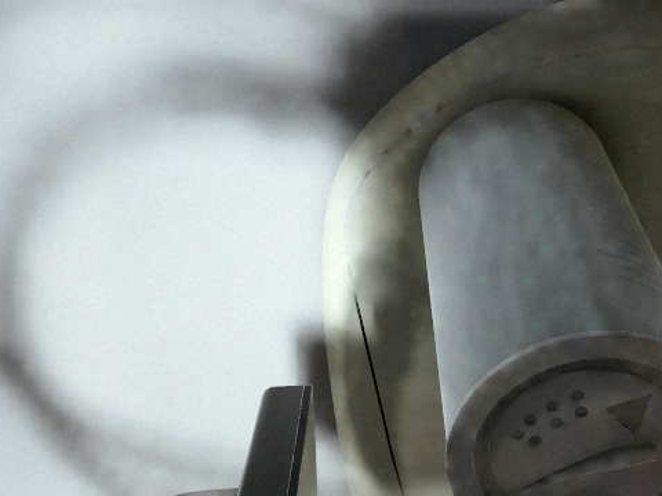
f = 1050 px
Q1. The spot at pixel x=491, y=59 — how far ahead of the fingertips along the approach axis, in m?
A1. 0.064 meters more.

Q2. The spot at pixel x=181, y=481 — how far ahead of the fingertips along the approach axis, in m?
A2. 0.090 meters more.

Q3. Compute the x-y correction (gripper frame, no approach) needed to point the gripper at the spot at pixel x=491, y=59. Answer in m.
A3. The sideways and vertical offset from the gripper's axis to the spot at pixel x=491, y=59 is 0.009 meters to the left and 0.048 meters up.

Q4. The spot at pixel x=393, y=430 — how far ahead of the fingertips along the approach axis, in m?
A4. 0.080 meters more.

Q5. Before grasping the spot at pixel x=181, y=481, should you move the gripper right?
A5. no

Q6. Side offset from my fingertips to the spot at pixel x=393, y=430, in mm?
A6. Roughly 29 millimeters to the left for the spot at pixel x=393, y=430.

